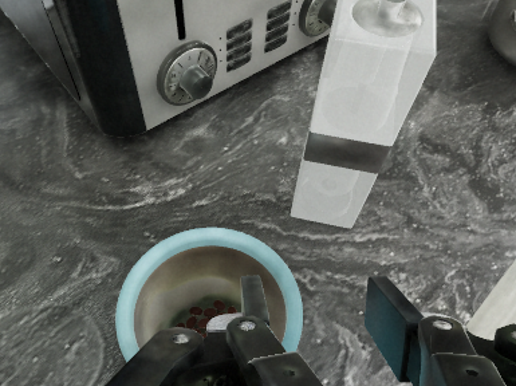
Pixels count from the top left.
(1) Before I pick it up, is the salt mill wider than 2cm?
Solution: Yes
